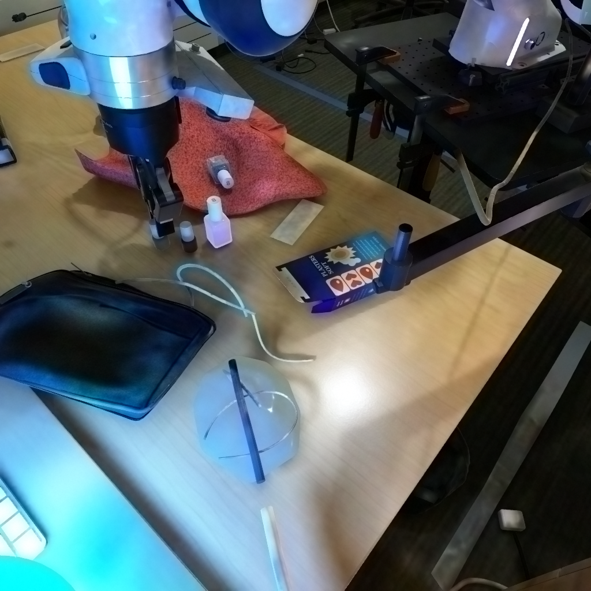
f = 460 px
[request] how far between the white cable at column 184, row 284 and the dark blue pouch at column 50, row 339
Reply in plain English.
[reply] Roughly 146 mm in a straight line.
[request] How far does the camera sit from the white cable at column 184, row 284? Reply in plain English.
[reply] 522 mm, roughly.
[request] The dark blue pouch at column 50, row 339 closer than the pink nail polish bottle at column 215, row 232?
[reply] Yes.
